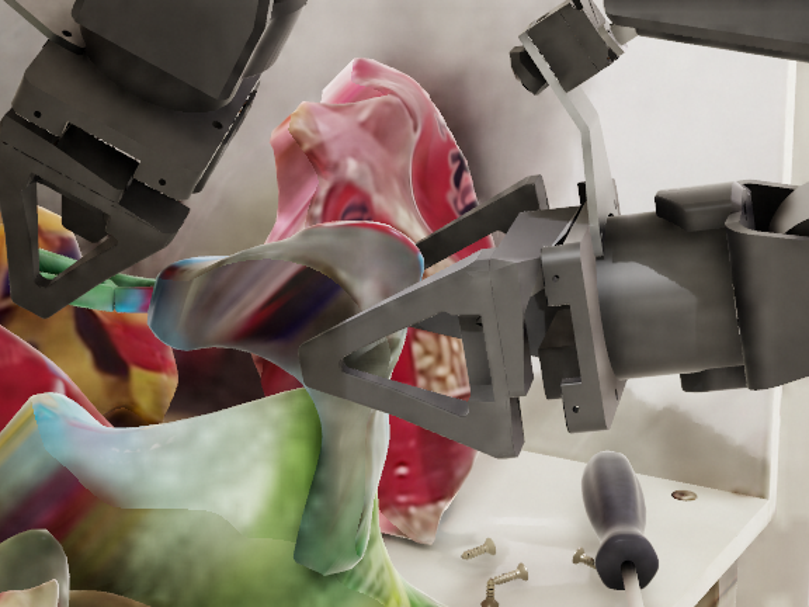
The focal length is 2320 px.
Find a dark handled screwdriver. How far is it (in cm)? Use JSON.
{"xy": [606, 514], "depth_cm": 99.3}
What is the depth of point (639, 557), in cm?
96.2
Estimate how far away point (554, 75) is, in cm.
77.5
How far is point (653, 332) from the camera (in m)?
0.777
